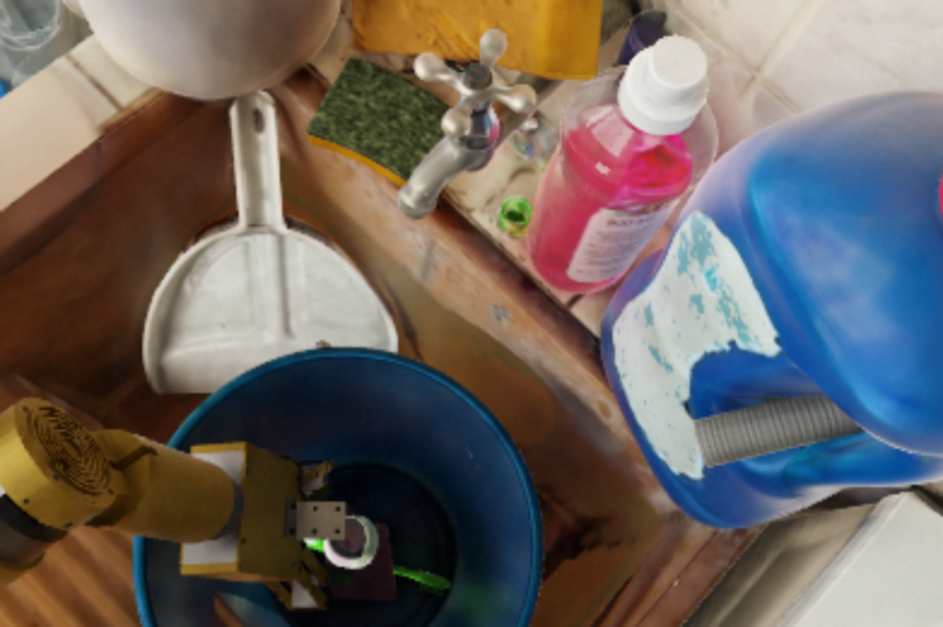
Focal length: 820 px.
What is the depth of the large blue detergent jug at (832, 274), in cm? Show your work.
True size ≈ 18.1 cm
Edges: (773, 125), (917, 484)
Size in pixels = √((917 − 773)² + (484 − 125)²) = 387 px
Depth = focal length × true size ÷ size in pixels = 820 × 18.1 ÷ 387 = 38.4 cm
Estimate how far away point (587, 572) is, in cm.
78.3
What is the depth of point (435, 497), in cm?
85.8
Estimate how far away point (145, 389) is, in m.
0.867
